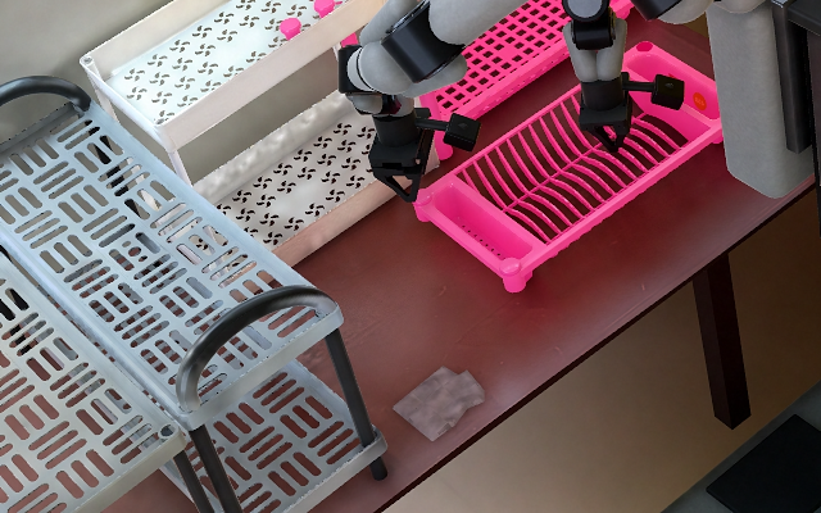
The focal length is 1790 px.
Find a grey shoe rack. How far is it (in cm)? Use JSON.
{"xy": [152, 246], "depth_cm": 251.2}
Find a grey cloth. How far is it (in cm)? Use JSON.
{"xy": [435, 417], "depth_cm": 226.0}
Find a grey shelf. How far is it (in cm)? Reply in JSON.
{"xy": [153, 461], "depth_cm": 193.2}
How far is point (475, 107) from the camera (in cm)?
258.7
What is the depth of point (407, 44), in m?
1.931
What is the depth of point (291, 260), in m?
2.509
